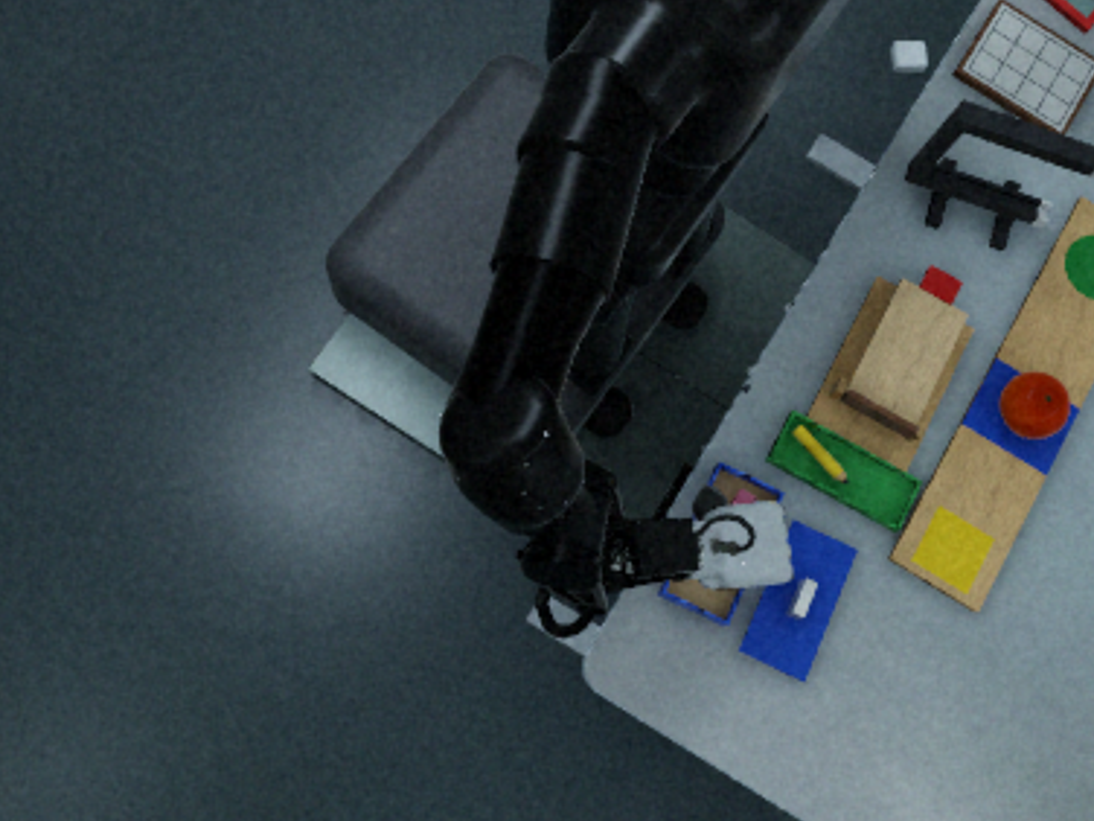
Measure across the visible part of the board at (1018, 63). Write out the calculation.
Actual size ~ 15.1 cm
Edge pixels: (974, 35), (1081, 103)
Size in the image = sqrt((1081 - 974)**2 + (103 - 35)**2) = 127 px
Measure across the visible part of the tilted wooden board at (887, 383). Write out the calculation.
Actual size ~ 28.2 cm
Edge pixels: (831, 497), (944, 271)
Size in the image = sqrt((944 - 831)**2 + (497 - 271)**2) = 253 px
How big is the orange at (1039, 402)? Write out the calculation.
Actual size ~ 7.1 cm
Edge pixels: (1003, 421), (1065, 390)
Size in the image = sqrt((1065 - 1003)**2 + (421 - 390)**2) = 69 px
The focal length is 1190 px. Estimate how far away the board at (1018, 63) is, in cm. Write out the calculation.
Depth = focal length * actual size / size in the image = 1190 * 15.1 / 127 = 141.5 cm
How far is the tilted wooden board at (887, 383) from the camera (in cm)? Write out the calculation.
Depth = focal length * actual size / size in the image = 1190 * 28.2 / 253 = 132.6 cm
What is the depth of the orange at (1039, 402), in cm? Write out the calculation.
Depth = focal length * actual size / size in the image = 1190 * 7.1 / 69 = 122.4 cm
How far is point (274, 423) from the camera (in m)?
1.91
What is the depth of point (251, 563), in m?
1.86
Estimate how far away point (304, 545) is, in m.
1.87
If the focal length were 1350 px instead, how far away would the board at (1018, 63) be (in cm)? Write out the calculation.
Depth = focal length * actual size / size in the image = 1350 * 15.1 / 127 = 160.5 cm
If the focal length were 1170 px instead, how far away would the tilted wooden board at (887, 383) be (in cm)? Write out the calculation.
Depth = focal length * actual size / size in the image = 1170 * 28.2 / 253 = 130.4 cm
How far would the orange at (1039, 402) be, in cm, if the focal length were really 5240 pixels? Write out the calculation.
Depth = focal length * actual size / size in the image = 5240 * 7.1 / 69 = 539.2 cm
